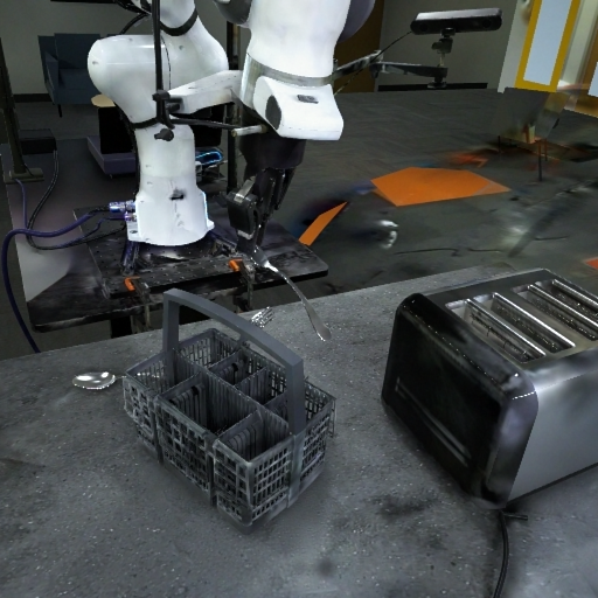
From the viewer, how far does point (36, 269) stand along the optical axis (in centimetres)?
113.3

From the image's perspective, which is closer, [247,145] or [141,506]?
[247,145]

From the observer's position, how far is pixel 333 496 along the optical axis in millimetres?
680

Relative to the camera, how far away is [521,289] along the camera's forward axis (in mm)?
785

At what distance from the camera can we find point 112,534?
2.030 ft

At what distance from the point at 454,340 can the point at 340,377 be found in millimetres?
254

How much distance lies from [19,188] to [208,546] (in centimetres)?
125.7

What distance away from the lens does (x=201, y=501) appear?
66.4cm

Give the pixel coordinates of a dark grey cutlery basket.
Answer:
(262,432)

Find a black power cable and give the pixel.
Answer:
[514, 515]

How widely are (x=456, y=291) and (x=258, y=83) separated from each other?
0.393 metres

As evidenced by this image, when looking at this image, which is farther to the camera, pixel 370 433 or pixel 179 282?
pixel 179 282

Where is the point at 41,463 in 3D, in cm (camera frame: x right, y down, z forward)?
(-32.3, 20.6, 70.1)

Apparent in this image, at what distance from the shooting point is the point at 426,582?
0.590 metres

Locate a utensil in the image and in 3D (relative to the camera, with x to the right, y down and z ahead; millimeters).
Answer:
(321,327), at (29, 37, 713)

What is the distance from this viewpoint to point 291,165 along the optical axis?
1.973 ft

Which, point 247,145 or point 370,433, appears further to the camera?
point 370,433

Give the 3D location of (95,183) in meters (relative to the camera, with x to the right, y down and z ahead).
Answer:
(-0.577, -0.326, 1.581)

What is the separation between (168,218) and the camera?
1128mm

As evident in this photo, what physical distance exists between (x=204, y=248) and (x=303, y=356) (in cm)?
42.7

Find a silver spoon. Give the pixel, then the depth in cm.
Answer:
[90,382], 83.6 cm
